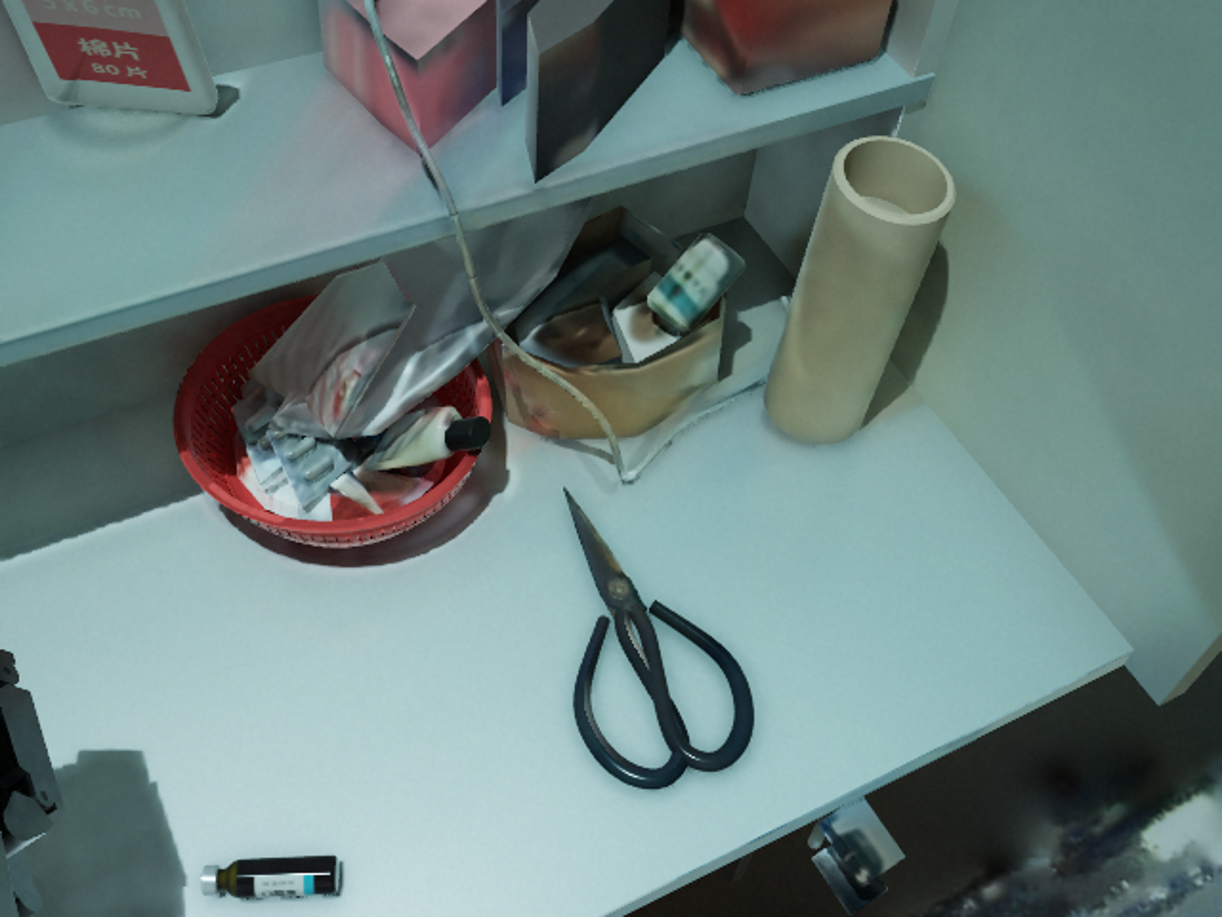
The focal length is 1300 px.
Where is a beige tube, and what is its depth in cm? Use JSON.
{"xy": [905, 188], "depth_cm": 72.0}
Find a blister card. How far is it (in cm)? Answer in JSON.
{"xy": [308, 455], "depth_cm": 72.7}
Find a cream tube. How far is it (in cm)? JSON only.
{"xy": [403, 438], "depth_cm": 73.4}
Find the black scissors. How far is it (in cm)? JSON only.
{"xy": [621, 610], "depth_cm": 72.2}
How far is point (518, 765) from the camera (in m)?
0.671
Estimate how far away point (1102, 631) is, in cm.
74.6
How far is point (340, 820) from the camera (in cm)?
64.6
